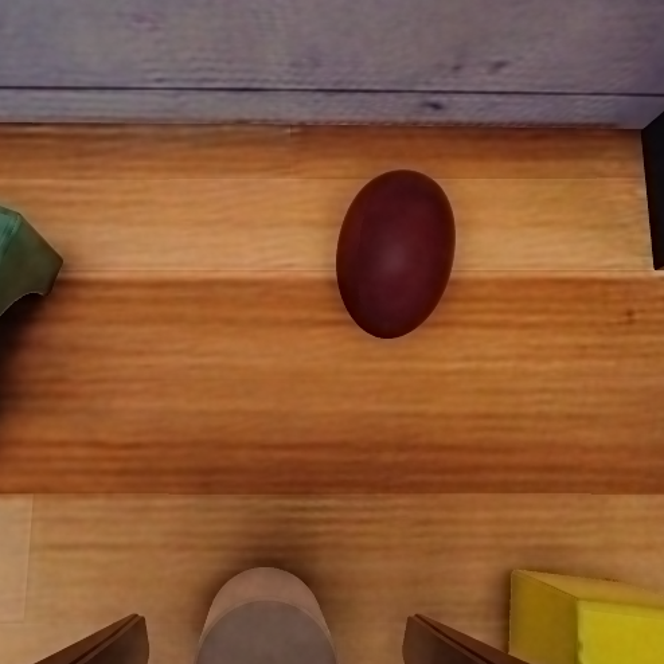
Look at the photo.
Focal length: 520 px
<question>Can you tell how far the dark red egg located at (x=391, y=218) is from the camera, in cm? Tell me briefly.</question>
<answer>The depth of the dark red egg located at (x=391, y=218) is 13.9 cm.</answer>
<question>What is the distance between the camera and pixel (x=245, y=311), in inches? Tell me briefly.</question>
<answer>The estimated depth of pixel (x=245, y=311) from the camera is 5.6 in.</answer>
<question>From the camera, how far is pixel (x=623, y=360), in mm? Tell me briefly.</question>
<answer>Pixel (x=623, y=360) sits 155 mm from the camera.</answer>
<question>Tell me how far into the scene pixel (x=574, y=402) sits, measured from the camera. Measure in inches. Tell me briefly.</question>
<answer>Seen from the camera, pixel (x=574, y=402) lies at a depth of 5.9 in.</answer>
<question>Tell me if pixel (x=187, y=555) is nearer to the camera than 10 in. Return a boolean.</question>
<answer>true</answer>
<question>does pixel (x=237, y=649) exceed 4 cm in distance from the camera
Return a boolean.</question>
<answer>true</answer>
